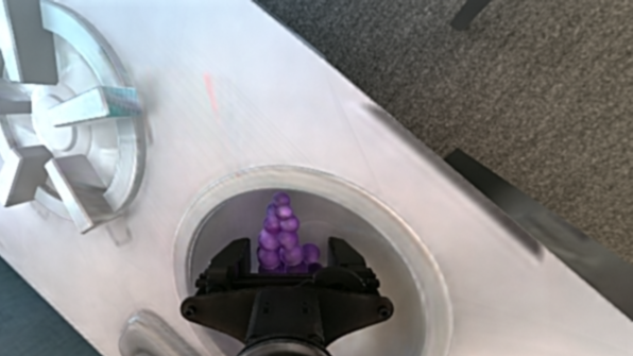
- Operator here: in the gripper camera, should I jog up or down to aim at the spot at (119,324)?
= down
- Operator here: in the gripper camera, should I jog up or down to aim at the spot at (46,320)?
= down
- Operator here: in the gripper camera, should I jog up or down to aim at the spot at (73,320)?
= down
